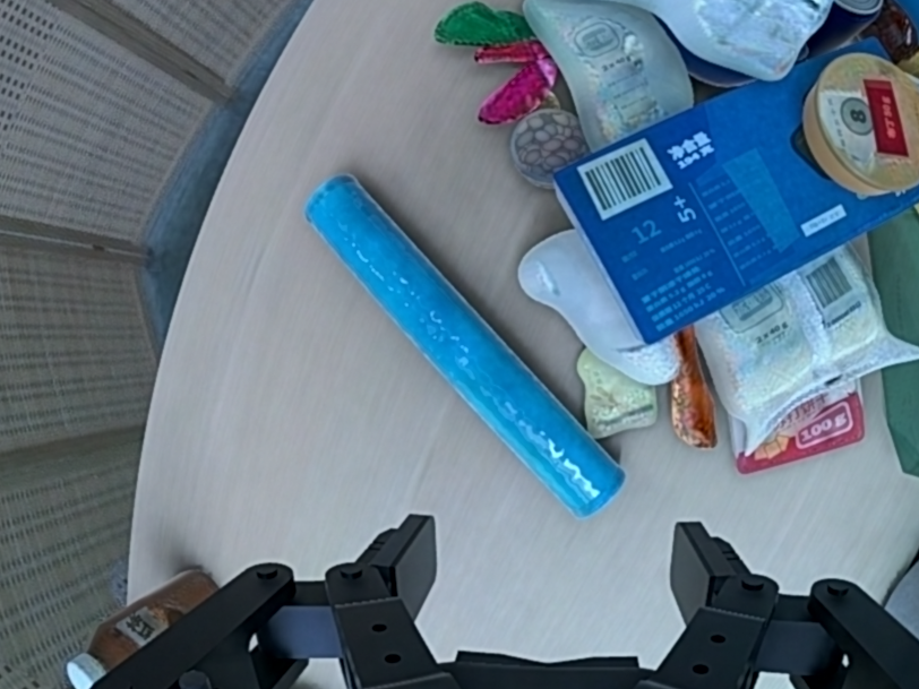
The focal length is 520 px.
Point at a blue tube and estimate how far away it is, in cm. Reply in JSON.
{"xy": [338, 216], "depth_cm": 32.5}
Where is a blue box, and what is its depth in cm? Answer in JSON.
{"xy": [703, 241], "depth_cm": 25.1}
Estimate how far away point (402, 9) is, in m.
0.359
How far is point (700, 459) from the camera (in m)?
0.364
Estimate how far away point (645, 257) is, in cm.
25.5
